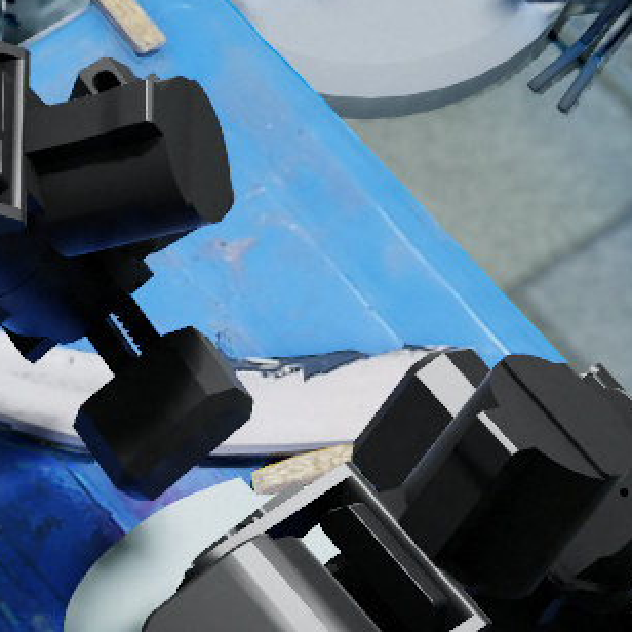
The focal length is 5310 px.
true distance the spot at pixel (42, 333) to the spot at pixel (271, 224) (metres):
0.30
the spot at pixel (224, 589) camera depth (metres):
1.74
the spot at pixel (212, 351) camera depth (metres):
2.07
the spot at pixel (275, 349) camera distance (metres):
2.33
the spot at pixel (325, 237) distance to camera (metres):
2.36
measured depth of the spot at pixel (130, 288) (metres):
2.07
